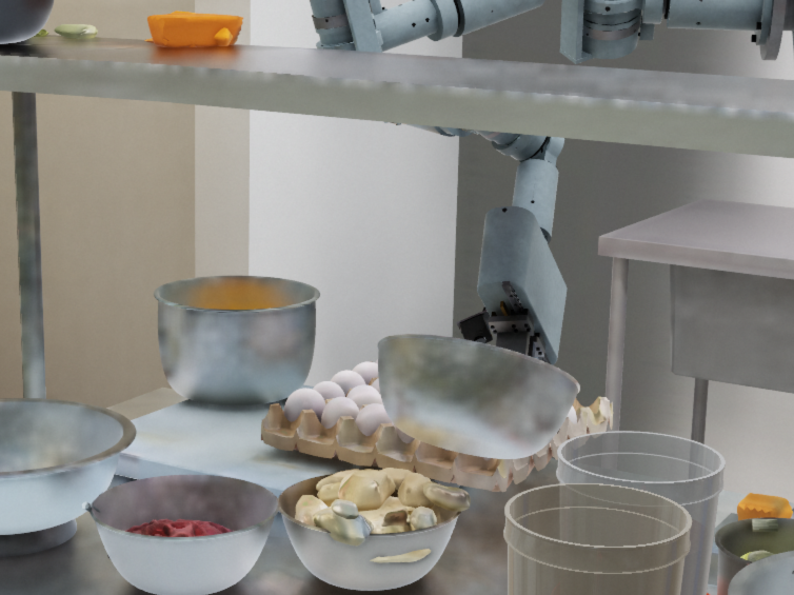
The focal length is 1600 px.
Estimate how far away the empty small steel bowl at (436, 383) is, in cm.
135.8
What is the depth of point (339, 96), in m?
1.256
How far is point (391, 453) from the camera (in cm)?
166.9
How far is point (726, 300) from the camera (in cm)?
332.5
